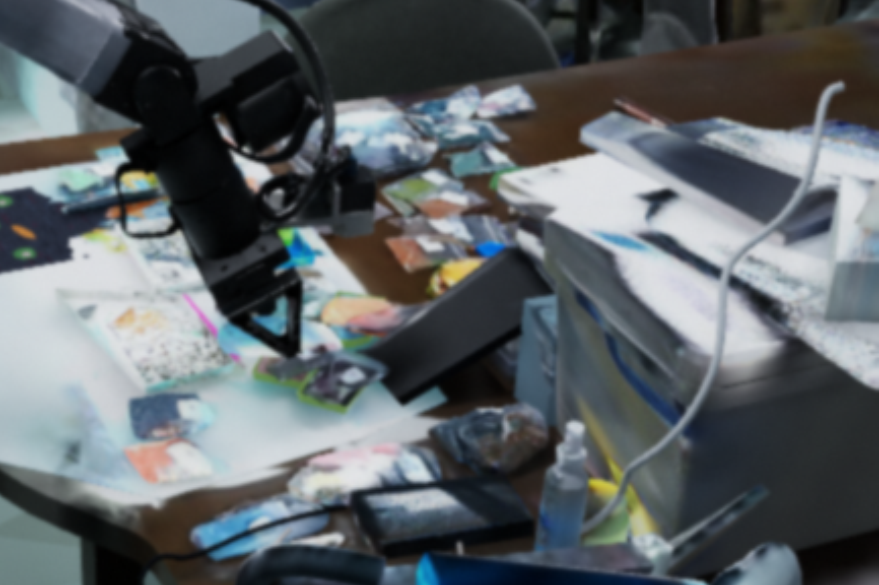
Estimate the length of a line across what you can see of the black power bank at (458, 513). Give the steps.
Actual span ≈ 12.5 cm
Edges: (357, 526), (523, 505)
Span in pixels = sqrt((523 - 357)^2 + (526 - 505)^2) = 167 px
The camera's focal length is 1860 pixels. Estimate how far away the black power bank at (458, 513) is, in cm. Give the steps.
Distance from the camera = focal length * actual span / span in pixels = 1860 * 12.5 / 167 = 139.2 cm
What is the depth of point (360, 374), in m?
1.496
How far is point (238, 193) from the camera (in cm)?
135.0
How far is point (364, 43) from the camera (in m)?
2.198
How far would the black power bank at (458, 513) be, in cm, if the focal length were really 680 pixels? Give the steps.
Distance from the camera = focal length * actual span / span in pixels = 680 * 12.5 / 167 = 50.9 cm
